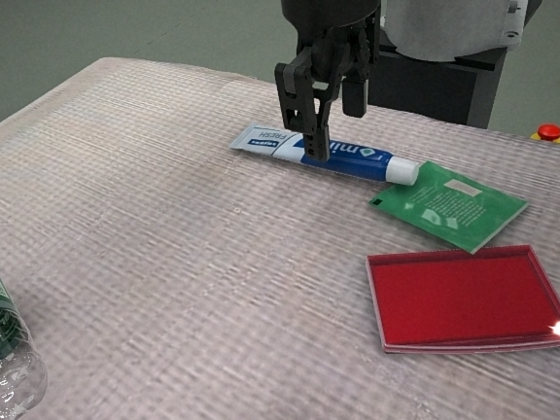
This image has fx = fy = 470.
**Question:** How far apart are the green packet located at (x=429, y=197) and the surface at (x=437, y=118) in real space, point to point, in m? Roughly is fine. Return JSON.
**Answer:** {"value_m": 0.26}

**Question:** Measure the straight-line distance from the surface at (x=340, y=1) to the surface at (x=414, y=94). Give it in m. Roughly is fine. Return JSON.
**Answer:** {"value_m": 0.34}

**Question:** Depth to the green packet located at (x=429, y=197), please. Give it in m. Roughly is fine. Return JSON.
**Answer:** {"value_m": 0.42}

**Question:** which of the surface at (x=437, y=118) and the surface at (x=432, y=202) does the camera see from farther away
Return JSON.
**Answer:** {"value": "surface at (x=437, y=118)"}

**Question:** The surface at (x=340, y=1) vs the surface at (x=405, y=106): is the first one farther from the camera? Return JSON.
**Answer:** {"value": false}

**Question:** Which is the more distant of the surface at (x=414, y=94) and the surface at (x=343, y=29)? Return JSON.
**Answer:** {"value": "surface at (x=414, y=94)"}

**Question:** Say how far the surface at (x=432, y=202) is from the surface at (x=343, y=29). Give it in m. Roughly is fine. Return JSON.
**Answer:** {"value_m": 0.16}

